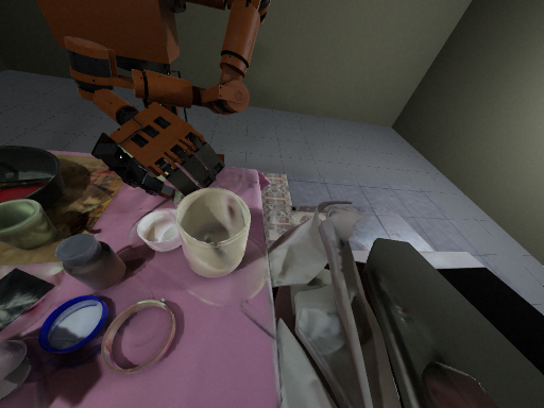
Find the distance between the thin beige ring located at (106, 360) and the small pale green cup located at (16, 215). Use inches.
12.6 inches
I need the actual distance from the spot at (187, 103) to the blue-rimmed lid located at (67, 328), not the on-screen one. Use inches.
21.1 inches
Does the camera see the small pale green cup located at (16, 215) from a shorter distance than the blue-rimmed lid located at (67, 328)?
no
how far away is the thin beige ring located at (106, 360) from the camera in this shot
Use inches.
10.0 inches
